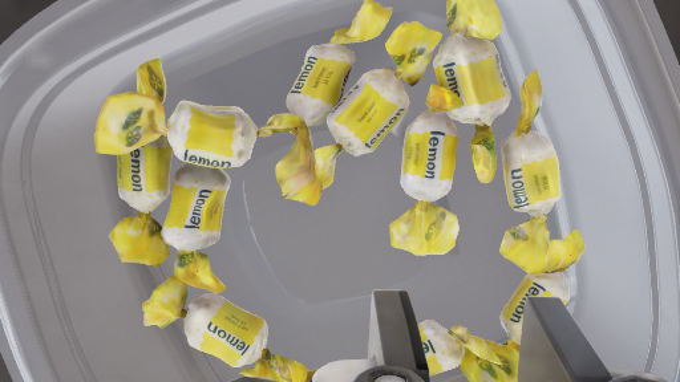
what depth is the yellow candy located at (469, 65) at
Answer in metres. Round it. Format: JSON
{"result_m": 0.22}
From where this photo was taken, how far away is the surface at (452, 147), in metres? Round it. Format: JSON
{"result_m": 0.23}
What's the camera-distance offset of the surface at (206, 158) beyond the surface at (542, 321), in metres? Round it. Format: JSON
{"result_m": 0.07}
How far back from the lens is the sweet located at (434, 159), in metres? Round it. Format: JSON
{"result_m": 0.23}
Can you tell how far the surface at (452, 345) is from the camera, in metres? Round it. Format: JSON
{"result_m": 0.25}
